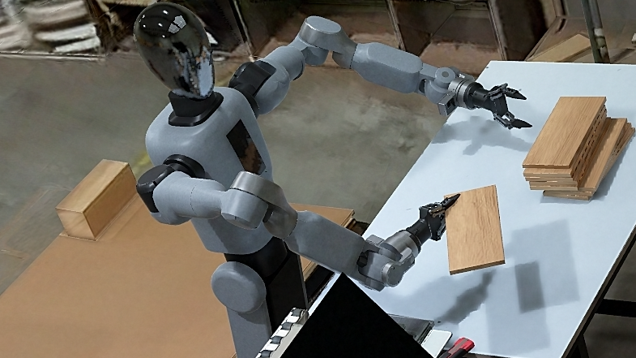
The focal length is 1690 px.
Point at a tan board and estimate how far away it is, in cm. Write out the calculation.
Location: (470, 230)
Endpoints: (446, 232), (500, 226)
Size in the image = sqrt((500 - 446)^2 + (232 - 226)^2) = 54 px
Real size ≈ 12.7 cm
Depth = focal length * real size / size in the image = 1690 * 12.7 / 54 = 397.5 cm
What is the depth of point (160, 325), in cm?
548.5
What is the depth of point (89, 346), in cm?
550.0
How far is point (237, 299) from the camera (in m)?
4.232
